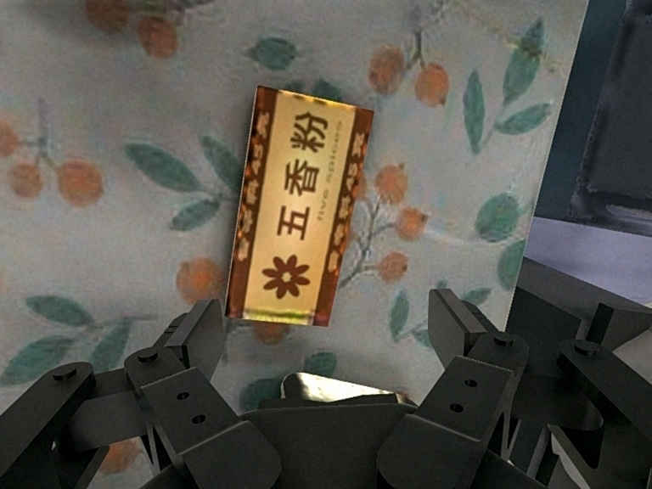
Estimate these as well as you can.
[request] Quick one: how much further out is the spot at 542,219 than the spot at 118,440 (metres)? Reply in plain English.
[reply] Depth difference is 0.566m.
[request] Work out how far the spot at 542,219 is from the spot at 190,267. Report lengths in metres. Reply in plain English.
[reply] It's about 0.634m.
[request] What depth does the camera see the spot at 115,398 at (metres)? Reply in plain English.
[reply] Maybe 0.099m.
